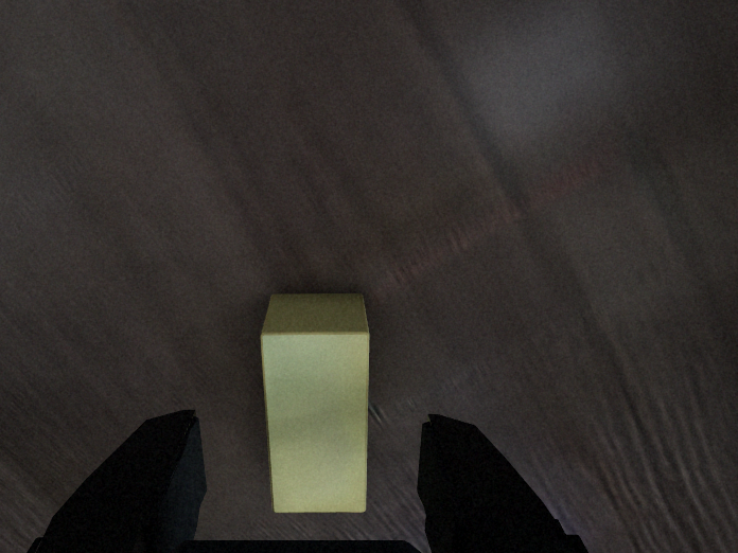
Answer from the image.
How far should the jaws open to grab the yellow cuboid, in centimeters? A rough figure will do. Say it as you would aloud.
Three centimetres.
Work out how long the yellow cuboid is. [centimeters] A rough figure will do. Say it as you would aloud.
Seven centimetres.
